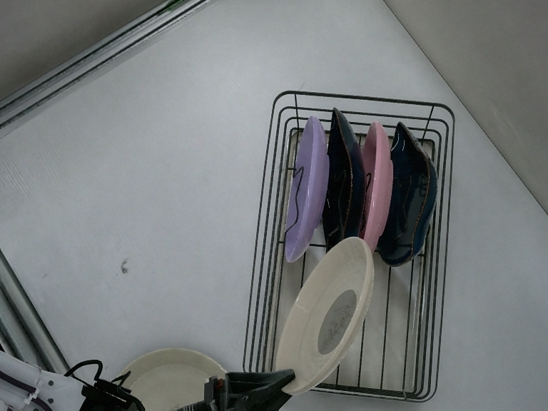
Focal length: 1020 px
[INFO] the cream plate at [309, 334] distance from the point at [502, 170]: 0.44 m
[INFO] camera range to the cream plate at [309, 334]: 1.25 m
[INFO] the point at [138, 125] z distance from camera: 1.56 m
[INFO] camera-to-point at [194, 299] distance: 1.48 m
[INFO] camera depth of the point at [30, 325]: 1.50 m
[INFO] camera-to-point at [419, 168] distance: 1.41 m
